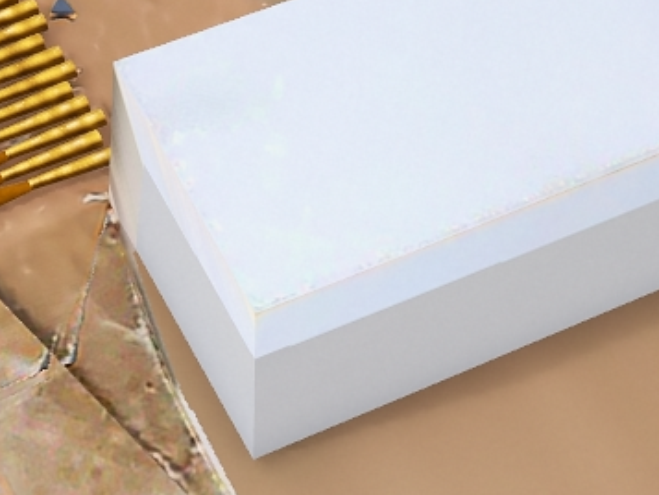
Does the gap between the lens and the white box located at column 595, row 109 exceed 1 m? Answer in JSON.
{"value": false}
What's the length of the vector from the white box located at column 595, row 109 to pixel column 318, row 115? Give it in m. Answer in JSON.
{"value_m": 0.088}
How far from the camera would you say pixel column 299, row 0 is? Give it in m. Answer in JSON.
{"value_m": 0.792}
What's the straight distance from pixel column 87, row 109 over to pixel column 24, row 481? Give it in m. Answer in JSON.
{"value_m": 0.150}
is pixel column 24, row 481 further away than 0.5 m from cam
Answer in JSON.
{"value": true}
